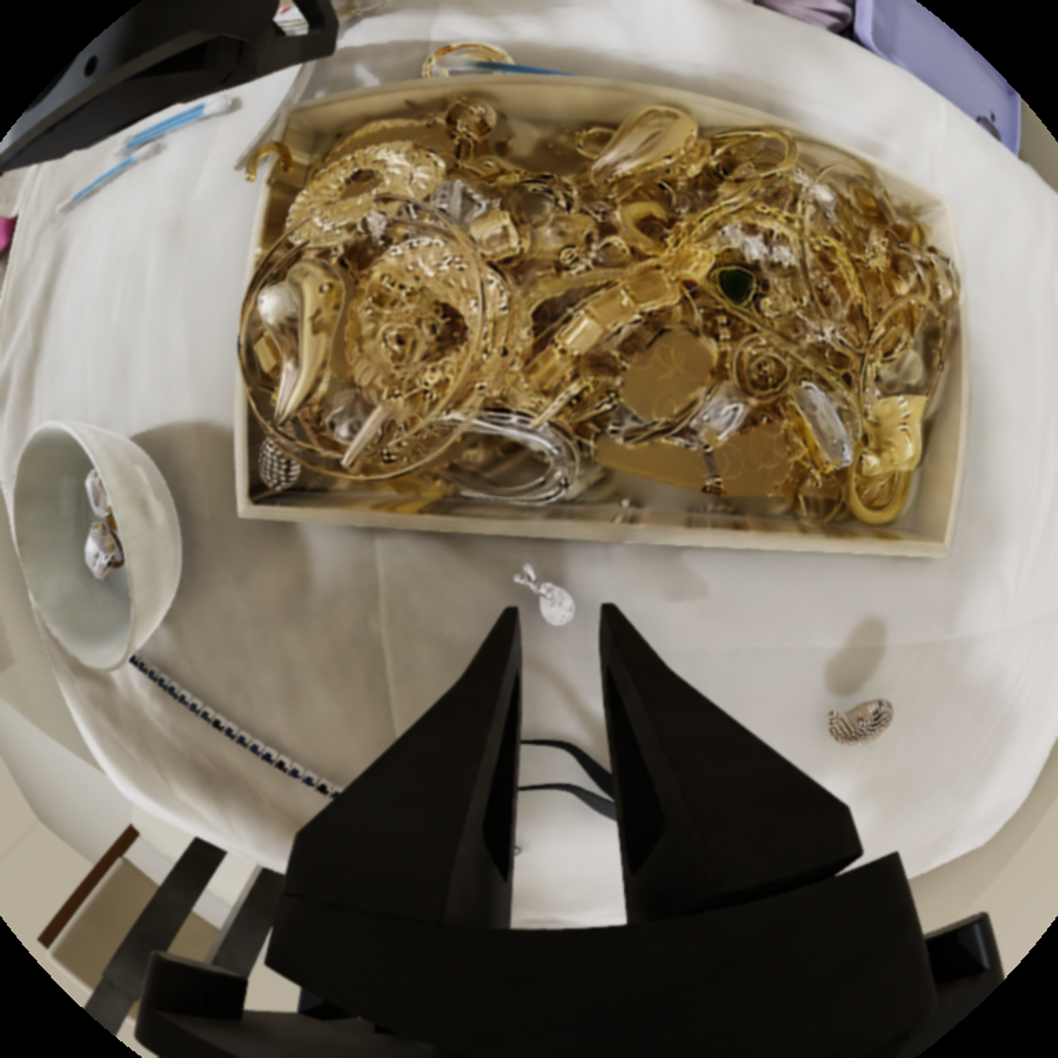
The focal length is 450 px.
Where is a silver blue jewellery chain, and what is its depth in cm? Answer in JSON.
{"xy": [229, 728], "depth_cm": 14.0}
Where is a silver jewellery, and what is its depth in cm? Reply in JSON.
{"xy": [559, 605], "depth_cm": 11.7}
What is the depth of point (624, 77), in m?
0.089
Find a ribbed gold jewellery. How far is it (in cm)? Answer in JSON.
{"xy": [386, 157], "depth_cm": 8.5}
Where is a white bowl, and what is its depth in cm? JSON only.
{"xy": [69, 609], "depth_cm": 10.9}
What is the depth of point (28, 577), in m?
0.095
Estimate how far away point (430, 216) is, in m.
0.091
